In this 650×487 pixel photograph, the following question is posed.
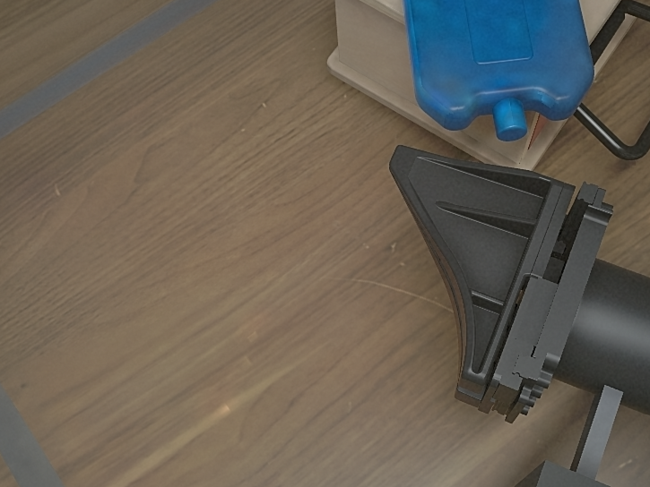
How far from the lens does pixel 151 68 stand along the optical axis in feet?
2.02

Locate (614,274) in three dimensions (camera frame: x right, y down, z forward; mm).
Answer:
(123, 13, 391)

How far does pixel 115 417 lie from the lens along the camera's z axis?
529mm

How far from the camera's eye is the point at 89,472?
0.52 metres

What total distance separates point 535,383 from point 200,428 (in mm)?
223

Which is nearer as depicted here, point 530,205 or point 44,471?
point 530,205

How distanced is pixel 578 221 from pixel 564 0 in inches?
5.00

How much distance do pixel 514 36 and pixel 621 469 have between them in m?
0.24

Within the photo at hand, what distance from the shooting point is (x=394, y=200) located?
0.57m

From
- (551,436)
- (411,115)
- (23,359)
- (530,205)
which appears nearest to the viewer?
(530,205)

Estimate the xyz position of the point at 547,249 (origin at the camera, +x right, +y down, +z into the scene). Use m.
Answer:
(0.095, 0.003, 0.394)

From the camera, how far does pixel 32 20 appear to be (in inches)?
24.95

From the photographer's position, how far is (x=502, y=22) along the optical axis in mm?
456

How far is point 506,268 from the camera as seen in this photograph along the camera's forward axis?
41.0 cm

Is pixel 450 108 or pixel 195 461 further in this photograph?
pixel 195 461

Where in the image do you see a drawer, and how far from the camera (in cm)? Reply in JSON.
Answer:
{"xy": [621, 153], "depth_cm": 51.8}

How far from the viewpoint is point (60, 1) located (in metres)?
0.64

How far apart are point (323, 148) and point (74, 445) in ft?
0.77
